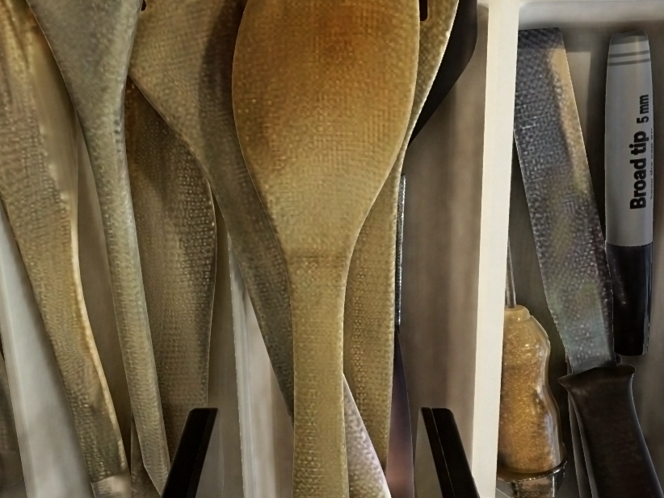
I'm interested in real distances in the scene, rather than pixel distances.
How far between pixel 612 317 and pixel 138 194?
20.7 cm

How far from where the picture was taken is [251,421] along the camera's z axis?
0.860ft

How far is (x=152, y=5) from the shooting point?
21.0 centimetres

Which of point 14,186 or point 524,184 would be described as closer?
point 14,186

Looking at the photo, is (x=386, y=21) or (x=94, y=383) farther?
(x=94, y=383)

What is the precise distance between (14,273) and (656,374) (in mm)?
280

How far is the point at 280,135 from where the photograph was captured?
0.660ft

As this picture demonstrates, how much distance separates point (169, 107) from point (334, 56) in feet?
0.207

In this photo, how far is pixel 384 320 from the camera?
0.250 metres

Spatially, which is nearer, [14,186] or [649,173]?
[14,186]

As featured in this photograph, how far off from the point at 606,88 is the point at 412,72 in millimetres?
117

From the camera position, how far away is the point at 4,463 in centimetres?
30.3

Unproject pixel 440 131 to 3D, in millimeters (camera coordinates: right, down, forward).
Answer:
(46, -50, 274)

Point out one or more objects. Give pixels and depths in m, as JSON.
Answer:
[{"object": "wooden utensil", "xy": [352, 70], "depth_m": 0.195}, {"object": "knife", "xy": [608, 447], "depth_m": 0.271}, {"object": "marker pen", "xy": [633, 313], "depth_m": 0.281}]

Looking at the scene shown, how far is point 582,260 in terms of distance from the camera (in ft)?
0.892

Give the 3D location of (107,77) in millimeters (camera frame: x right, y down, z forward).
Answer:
(-75, -57, 212)

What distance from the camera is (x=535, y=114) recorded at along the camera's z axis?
0.265m

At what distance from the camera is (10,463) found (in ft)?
0.996
